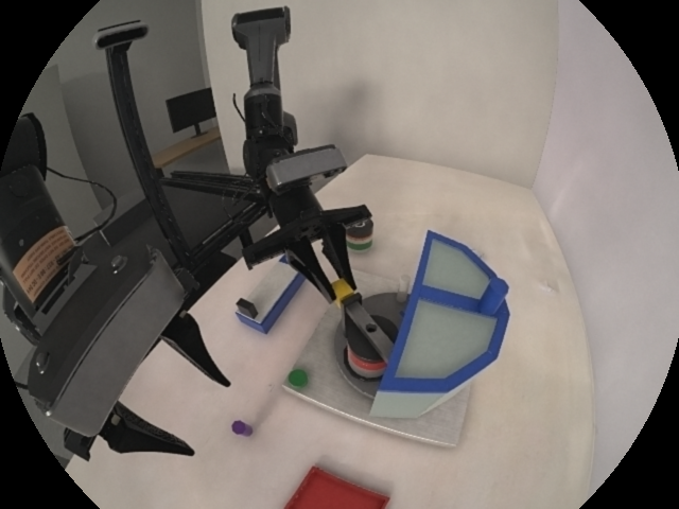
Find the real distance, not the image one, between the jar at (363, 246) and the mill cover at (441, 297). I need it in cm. 24.1 centimeters
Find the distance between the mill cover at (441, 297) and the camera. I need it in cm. 19.8 centimeters
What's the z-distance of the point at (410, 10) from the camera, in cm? 45.9 centimeters
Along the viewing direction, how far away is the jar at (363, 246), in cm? 42.8 centimeters
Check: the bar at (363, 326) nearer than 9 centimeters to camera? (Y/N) N
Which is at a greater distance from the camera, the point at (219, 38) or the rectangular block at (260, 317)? The point at (219, 38)
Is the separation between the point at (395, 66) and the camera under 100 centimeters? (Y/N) Y
